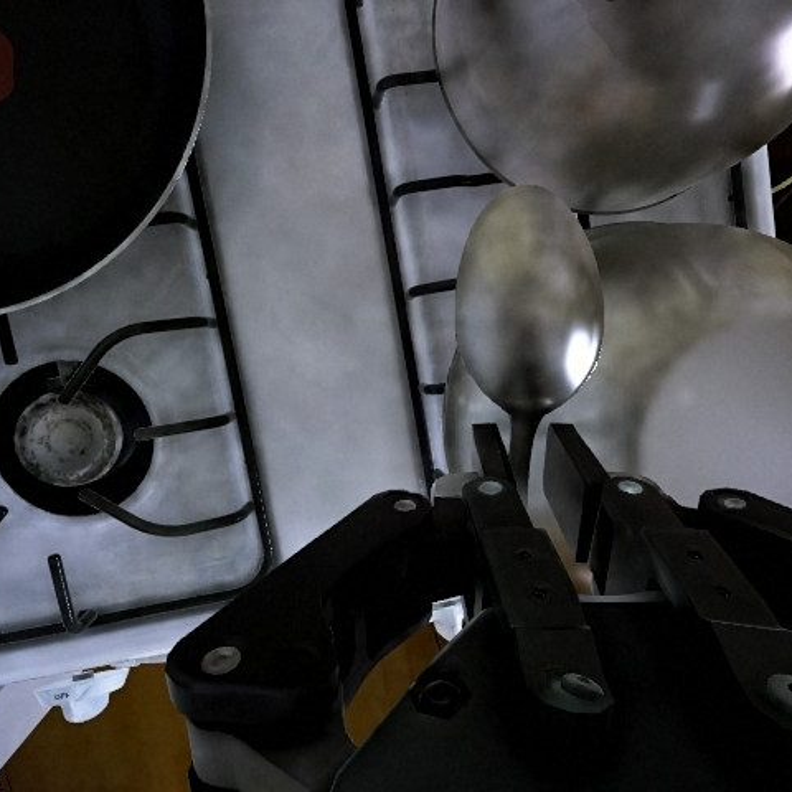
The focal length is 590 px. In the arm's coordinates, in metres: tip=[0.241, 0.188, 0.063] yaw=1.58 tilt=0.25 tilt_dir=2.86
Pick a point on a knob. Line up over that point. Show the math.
Knob: pixel (86, 690)
Going straight down, the gripper lands at: (445, 402)
Offset right in the image ≈ -0.237 m
Offset up in the image ≈ -0.209 m
Image right, in the arm's axes = (cos(yaw), sin(yaw)) = (cos(1.58), sin(1.58)) = (-0.009, 1.000)
Image up, in the arm's axes = (-sin(yaw), cos(yaw)) = (-1.000, -0.009)
Move = offset right × image right + offset up × image up = -0.237 × (-0.009, 1.000) + (-0.209) × (-1.000, -0.009) = (0.211, -0.235) m
New position = tip + move = (0.241, 0.188) + (0.211, -0.235) = (0.452, -0.047) m
Distance to move = √(0.211² + (-0.235)²) = 0.316 m
Lined up to begin with (within 0.02 m)? 0.316 ≥ 0.02, so no
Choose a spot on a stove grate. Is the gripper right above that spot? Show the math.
Stove grate: pixel (91, 614)
Going straight down, the gripper lands at: (445, 402)
Offset right in the image ≈ -0.210 m
Offset up in the image ≈ -0.134 m
Image right, in the arm's axes = (cos(yaw), sin(yaw)) = (cos(1.58), sin(1.58)) = (-0.009, 1.000)
Image up, in the arm's axes = (-sin(yaw), cos(yaw)) = (-1.000, -0.009)
Move = offset right × image right + offset up × image up = -0.210 × (-0.009, 1.000) + (-0.134) × (-1.000, -0.009) = (0.136, -0.209) m
New position = tip + move = (0.241, 0.188) + (0.136, -0.209) = (0.377, -0.021) m
Distance to move = √(0.136² + (-0.209)²) = 0.249 m
Lined up (within 0.02 m)? 0.249 ≥ 0.02, so no
